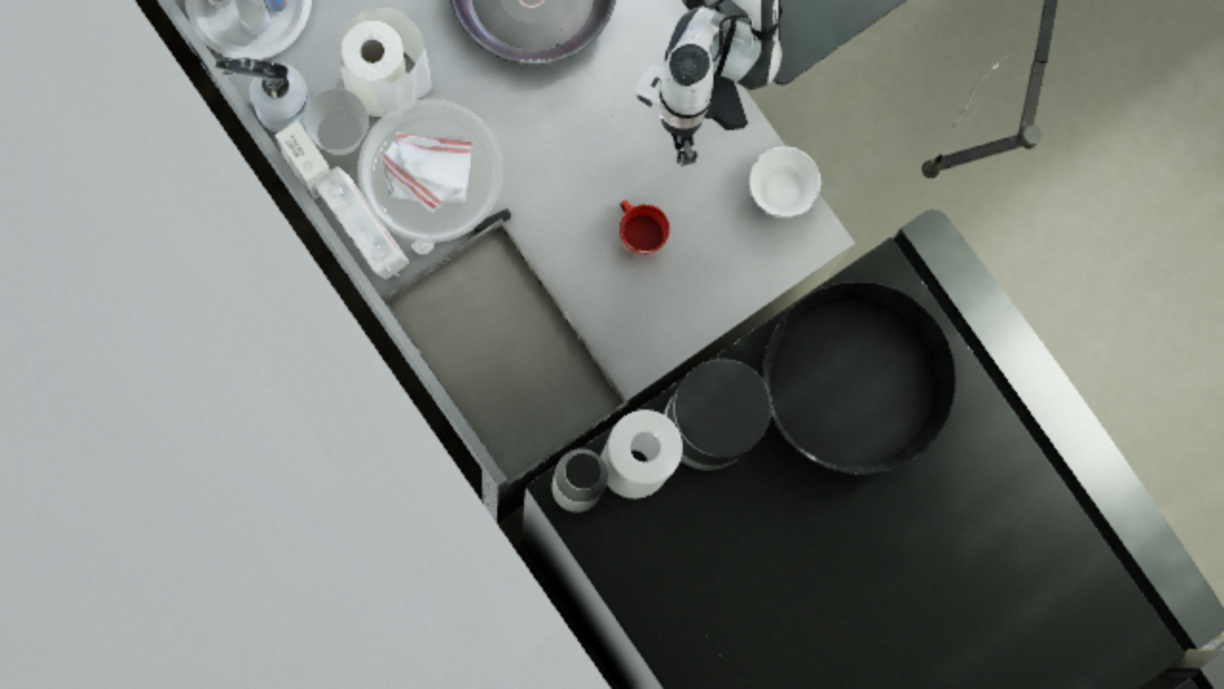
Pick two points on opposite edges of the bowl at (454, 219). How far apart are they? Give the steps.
Physical span ≈ 26.0 cm
Opposite edges: (358, 170), (502, 170)
Span in the image = 502 − 358 = 144 px
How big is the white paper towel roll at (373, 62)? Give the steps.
Physical span ≈ 15.2 cm
Opposite edges: (340, 70), (426, 51)
Span in the image = √((426 − 340)² + (70 − 51)²) = 88 px
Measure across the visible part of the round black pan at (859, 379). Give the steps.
Physical span ≈ 27.9 cm
Opposite edges: (859, 281), (859, 474)
Span in the image = 474 − 281 = 193 px
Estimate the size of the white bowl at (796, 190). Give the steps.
Physical span ≈ 12.9 cm
Opposite edges: (749, 182), (820, 182)
Span in the image = 820 − 749 = 71 px
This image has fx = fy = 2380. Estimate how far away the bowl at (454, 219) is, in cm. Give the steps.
Depth = focal length × physical span / span in the image = 2380 × 26.0 / 144 = 429.7 cm
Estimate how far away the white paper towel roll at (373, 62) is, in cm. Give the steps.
Depth = focal length × physical span / span in the image = 2380 × 15.2 / 88 = 411.1 cm
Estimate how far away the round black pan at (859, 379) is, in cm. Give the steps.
Depth = focal length × physical span / span in the image = 2380 × 27.9 / 193 = 344.1 cm
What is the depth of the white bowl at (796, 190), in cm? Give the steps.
Depth = focal length × physical span / span in the image = 2380 × 12.9 / 71 = 432.4 cm
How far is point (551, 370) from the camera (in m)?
4.310
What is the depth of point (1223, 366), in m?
5.315
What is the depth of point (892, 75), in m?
5.370
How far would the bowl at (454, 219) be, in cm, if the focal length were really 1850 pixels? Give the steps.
Depth = focal length × physical span / span in the image = 1850 × 26.0 / 144 = 334.0 cm
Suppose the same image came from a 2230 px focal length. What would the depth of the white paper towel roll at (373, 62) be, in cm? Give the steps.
Depth = focal length × physical span / span in the image = 2230 × 15.2 / 88 = 385.2 cm
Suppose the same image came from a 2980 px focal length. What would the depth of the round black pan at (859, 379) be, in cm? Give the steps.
Depth = focal length × physical span / span in the image = 2980 × 27.9 / 193 = 430.8 cm
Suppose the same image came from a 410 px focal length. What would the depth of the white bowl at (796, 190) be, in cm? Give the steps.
Depth = focal length × physical span / span in the image = 410 × 12.9 / 71 = 74.5 cm
